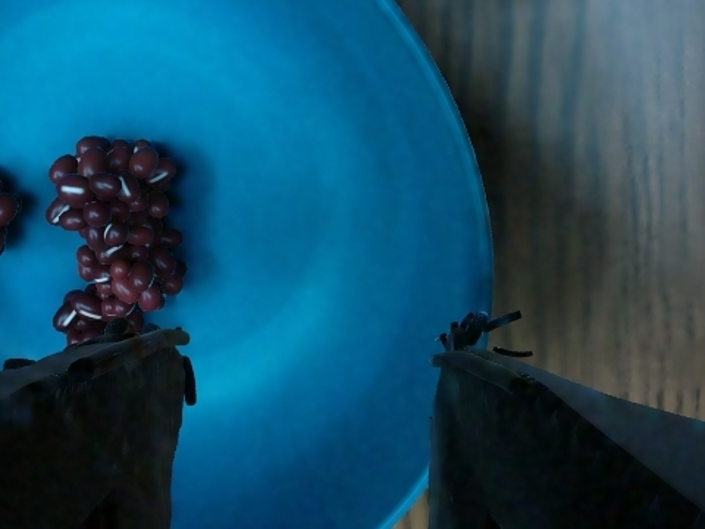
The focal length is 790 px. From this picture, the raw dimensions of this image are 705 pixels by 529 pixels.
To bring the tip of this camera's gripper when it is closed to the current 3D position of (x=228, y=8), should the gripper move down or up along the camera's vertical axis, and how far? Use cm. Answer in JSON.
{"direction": "up", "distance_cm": 7.5}

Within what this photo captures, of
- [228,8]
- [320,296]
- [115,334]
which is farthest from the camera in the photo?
[320,296]

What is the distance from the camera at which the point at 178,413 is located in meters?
0.090

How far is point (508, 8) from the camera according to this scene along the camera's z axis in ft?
0.624

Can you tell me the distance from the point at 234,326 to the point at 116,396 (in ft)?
0.509

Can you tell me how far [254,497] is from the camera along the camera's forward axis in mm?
198

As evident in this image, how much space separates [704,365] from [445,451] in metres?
0.174

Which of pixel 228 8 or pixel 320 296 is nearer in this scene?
pixel 228 8

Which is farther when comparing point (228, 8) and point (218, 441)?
point (218, 441)

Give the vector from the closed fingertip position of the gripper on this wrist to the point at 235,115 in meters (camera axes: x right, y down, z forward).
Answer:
(-0.024, -0.052, 0.103)

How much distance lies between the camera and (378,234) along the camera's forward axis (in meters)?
0.201

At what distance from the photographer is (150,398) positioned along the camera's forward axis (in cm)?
7.6

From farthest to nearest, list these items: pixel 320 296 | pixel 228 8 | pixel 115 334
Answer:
pixel 320 296
pixel 228 8
pixel 115 334

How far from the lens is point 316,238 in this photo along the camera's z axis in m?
0.209

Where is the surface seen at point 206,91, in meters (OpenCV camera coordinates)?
(-0.036, -0.042, 0.194)

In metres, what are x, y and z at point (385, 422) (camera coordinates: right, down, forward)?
(0.008, 0.036, 0.181)

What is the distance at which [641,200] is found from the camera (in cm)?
20.8

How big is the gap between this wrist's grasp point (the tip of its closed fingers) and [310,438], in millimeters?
112

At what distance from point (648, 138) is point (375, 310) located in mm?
82

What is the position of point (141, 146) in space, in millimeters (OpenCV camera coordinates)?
(-51, -28, 190)

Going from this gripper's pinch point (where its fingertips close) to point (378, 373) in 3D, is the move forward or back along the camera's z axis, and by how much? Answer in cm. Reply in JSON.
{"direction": "forward", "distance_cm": 9.9}

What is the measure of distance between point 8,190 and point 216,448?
0.287 ft

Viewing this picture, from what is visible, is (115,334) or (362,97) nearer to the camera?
(115,334)

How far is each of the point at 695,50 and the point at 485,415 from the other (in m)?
0.161

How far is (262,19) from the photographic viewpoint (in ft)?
0.609

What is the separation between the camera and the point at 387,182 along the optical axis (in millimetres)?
193

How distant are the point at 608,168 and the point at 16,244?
0.156 meters
